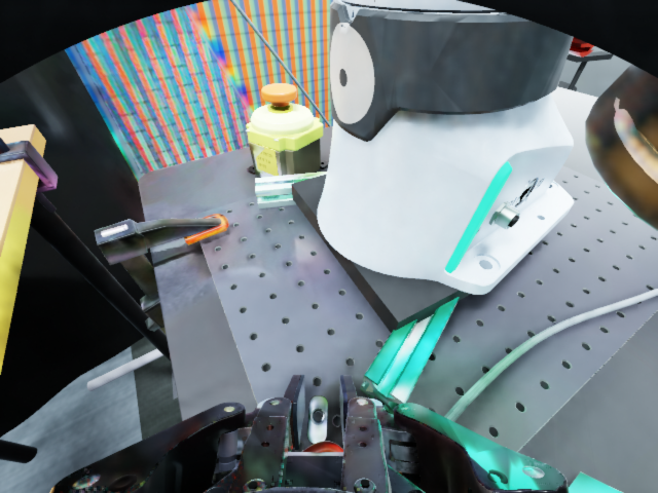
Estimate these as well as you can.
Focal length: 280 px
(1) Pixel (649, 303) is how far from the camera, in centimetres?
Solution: about 22.0 cm
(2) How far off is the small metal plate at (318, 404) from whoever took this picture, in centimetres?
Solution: about 16.7 cm
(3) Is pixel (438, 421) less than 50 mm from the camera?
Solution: no
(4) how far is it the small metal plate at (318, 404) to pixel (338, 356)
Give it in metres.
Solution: about 0.033 m
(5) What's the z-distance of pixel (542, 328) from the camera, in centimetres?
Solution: about 20.5 cm
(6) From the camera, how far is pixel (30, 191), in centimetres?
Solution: about 35.2 cm
